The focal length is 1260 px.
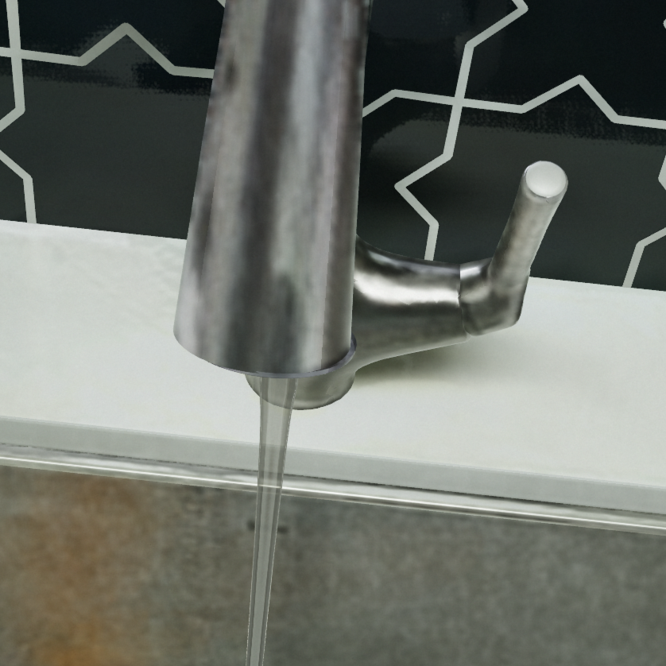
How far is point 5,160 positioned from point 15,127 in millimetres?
22

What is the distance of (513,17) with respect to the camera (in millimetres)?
582

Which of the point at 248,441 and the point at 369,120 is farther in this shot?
the point at 369,120

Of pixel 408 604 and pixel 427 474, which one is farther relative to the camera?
pixel 408 604

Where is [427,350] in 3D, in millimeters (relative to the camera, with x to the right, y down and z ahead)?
(47, 9, 637)

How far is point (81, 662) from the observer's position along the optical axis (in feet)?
2.253

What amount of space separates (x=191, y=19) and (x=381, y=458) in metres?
0.223

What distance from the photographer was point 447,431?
0.598 metres

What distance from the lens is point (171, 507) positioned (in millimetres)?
603

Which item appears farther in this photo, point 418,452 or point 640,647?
point 640,647

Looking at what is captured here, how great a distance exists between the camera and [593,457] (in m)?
0.594

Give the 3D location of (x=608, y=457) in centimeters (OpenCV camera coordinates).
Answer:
(13.0, 5.9, 59.5)

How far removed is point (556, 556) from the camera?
0.610 metres

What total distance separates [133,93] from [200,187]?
0.368 m

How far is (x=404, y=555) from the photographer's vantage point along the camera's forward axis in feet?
2.018

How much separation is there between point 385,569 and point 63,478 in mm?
162

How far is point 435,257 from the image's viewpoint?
26.84 inches
